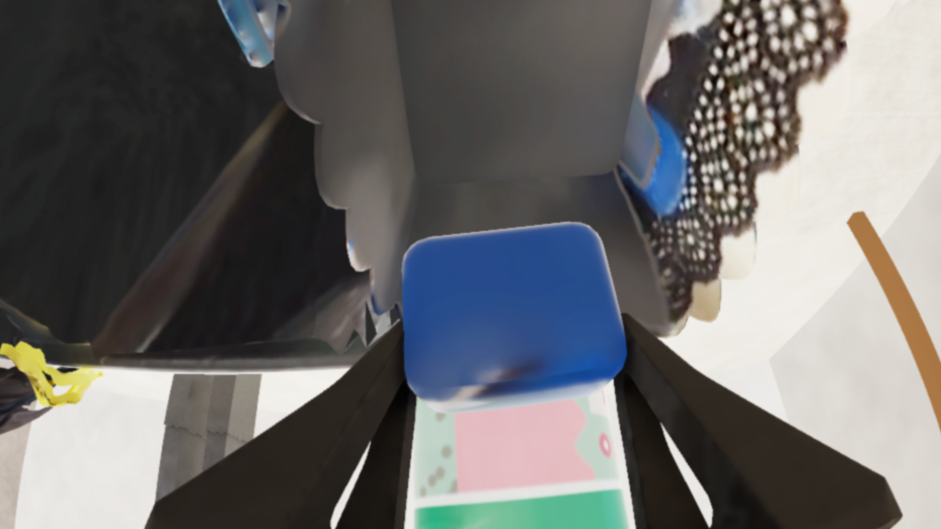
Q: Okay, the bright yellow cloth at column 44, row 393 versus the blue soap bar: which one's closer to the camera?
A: the blue soap bar
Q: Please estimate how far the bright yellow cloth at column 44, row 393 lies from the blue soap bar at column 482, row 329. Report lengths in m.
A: roughly 0.467 meters
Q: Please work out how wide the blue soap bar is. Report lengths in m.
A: roughly 0.049 meters
